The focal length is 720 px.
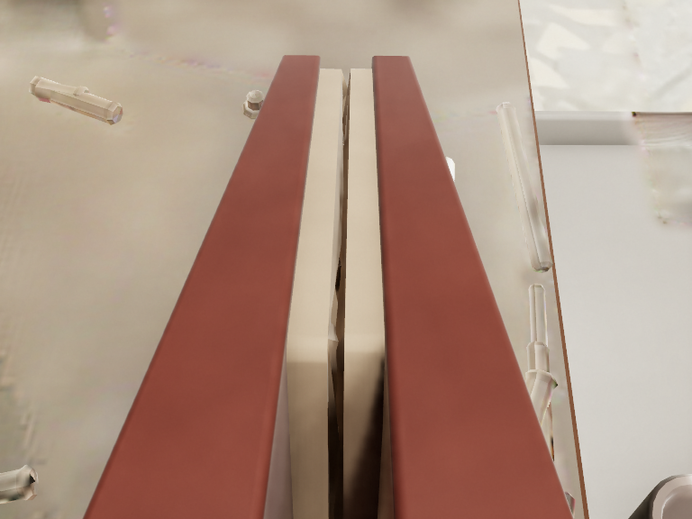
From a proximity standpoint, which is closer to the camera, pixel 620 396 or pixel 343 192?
pixel 343 192

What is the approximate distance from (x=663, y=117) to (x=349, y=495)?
31.0cm

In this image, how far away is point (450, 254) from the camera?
1.56 inches

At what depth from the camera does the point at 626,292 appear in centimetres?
27.9

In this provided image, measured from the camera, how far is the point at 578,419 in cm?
25.3

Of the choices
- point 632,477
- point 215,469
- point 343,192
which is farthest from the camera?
point 632,477

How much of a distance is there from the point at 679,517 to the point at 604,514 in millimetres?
42

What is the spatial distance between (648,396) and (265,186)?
246mm

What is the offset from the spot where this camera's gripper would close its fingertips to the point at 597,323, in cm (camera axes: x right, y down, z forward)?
(9.5, 3.3, 20.0)

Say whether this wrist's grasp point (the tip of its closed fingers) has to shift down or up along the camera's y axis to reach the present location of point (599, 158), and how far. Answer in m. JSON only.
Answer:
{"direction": "up", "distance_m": 0.035}

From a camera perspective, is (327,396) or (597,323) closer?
(327,396)

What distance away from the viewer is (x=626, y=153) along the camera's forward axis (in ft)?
1.030

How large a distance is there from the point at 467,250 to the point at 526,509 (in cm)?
1.7

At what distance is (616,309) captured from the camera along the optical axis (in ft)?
0.903

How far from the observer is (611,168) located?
31.0cm

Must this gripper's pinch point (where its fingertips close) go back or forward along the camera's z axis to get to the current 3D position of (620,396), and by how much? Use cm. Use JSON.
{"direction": "forward", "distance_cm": 18.5}

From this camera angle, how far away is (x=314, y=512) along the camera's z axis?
0.040 m

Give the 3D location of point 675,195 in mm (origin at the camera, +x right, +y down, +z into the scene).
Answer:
(138, -27, 302)

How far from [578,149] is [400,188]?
0.290 m

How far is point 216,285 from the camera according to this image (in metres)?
0.037

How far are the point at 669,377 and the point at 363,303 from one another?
0.839 ft

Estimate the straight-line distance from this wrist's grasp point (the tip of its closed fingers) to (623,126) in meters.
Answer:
0.271

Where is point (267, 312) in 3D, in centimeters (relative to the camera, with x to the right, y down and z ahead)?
(-0.4, 0.3, 3.5)

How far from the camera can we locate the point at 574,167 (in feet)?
1.018

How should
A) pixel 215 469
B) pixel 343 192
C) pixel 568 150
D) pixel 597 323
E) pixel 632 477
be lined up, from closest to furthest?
pixel 215 469 < pixel 343 192 < pixel 632 477 < pixel 597 323 < pixel 568 150

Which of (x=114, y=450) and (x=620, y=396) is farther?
(x=620, y=396)

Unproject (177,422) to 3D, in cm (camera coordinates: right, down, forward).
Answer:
(-0.7, 0.7, 2.9)
